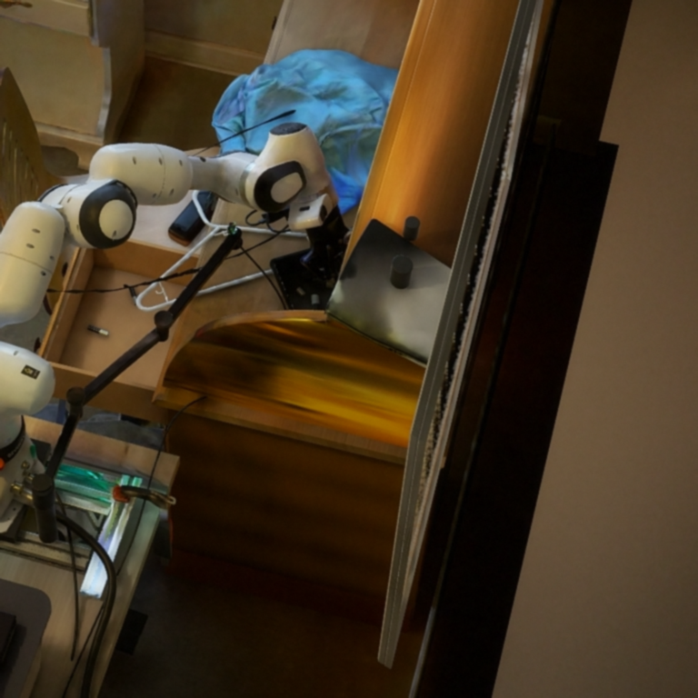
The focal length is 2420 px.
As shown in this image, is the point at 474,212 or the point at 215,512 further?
the point at 215,512

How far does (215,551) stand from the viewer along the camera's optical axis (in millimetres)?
5085

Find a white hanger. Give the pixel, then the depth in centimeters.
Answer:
(194,194), 477.8 centimeters

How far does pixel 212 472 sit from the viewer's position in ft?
15.68

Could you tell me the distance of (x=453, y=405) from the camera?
3.98 meters

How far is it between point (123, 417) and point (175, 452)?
50.7 cm

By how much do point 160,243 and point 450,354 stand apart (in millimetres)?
1798

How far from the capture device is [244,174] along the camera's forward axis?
14.590 ft

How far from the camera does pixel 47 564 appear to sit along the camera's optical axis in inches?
172.53

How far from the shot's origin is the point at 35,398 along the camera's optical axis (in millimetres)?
4088

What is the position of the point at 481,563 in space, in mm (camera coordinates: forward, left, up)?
(5277, -288, -466)

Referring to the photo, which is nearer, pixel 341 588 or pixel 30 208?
pixel 30 208

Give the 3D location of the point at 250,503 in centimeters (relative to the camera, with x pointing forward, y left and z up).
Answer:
(485.7, 19.8, -31.1)

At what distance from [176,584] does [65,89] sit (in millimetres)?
1244

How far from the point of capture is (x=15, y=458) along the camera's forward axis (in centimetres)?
432.2

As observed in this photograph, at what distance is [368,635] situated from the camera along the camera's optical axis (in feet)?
16.99

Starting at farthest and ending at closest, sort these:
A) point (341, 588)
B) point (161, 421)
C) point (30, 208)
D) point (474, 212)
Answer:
point (341, 588) → point (161, 421) → point (30, 208) → point (474, 212)

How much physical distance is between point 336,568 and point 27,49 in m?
1.55
